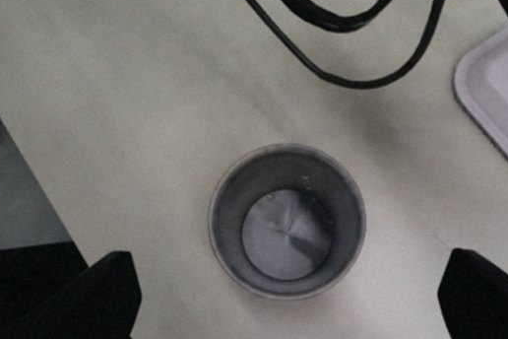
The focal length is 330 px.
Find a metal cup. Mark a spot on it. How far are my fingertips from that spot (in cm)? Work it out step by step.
Where the fingertips would meet: at (290, 273), depth: about 10.5 cm
Metal cup: at (268, 235), depth: about 21.5 cm
Ahead = object depth - fingertip depth = 21.5 - 10.5 = 11.0 cm
Right of the fingertips: about -1.2 cm
Down from the fingertips: about 0.0 cm
Total distance = sqrt(ahead^2 + right^2 + down^2) = sqrt(11.0^2 + (-1.2)^2 + 0.0^2) = 11.1 cm
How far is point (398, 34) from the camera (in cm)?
25.3
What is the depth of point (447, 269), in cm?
10.4
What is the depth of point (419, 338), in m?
0.21
